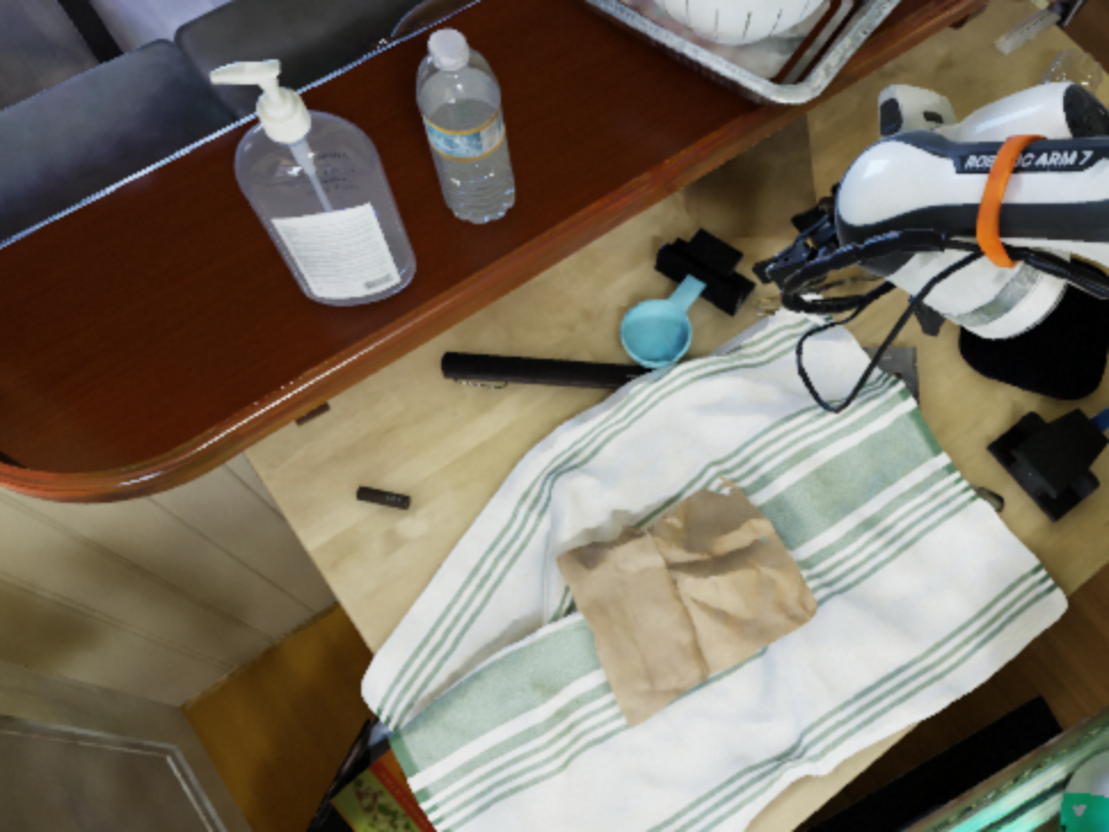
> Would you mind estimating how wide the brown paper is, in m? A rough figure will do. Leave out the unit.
0.20
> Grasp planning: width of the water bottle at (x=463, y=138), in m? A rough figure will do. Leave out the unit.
0.06
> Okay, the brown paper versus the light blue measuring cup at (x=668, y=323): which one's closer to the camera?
brown paper
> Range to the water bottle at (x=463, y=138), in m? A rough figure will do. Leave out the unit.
0.80
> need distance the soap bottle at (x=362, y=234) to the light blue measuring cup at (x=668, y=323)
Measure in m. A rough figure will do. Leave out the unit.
0.36
